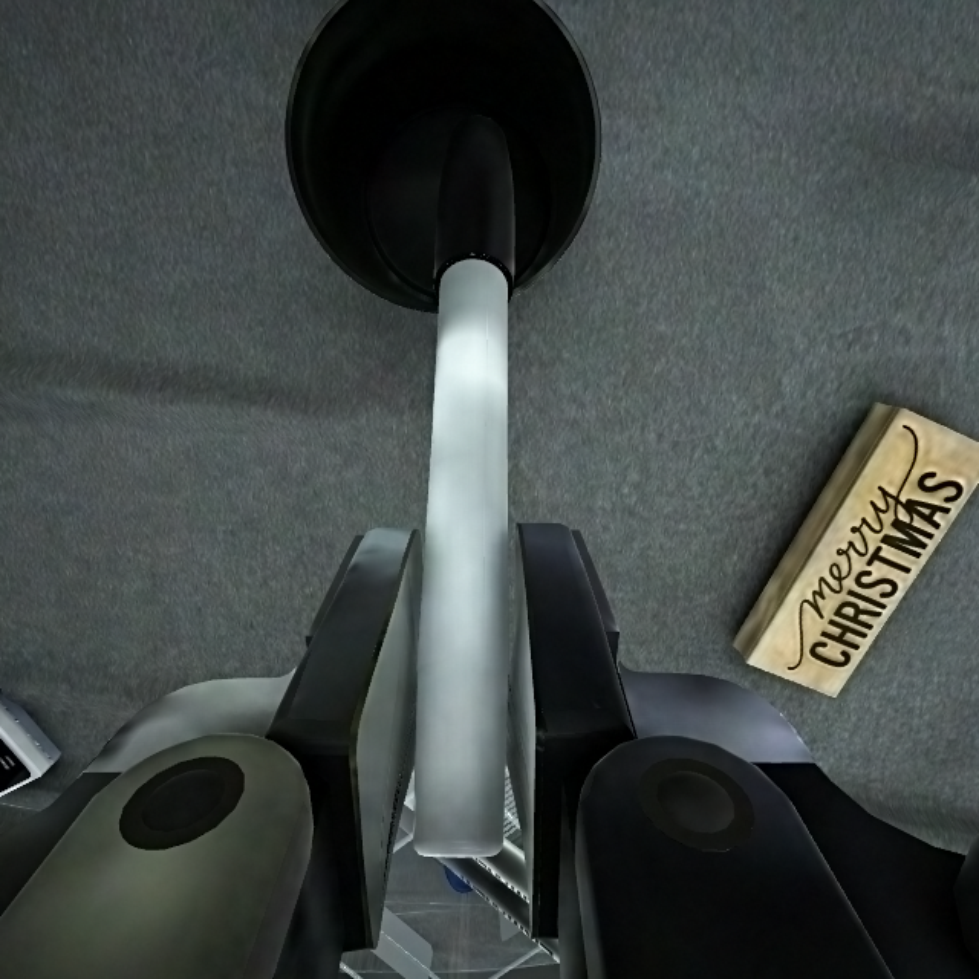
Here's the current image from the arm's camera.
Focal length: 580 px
Give your best guess for how wide the white marker located at (476, 442) is. Roughly is fine.

1 cm

Which is the more faraway one, the white marker located at (476, 442) or the wooden block?

the wooden block

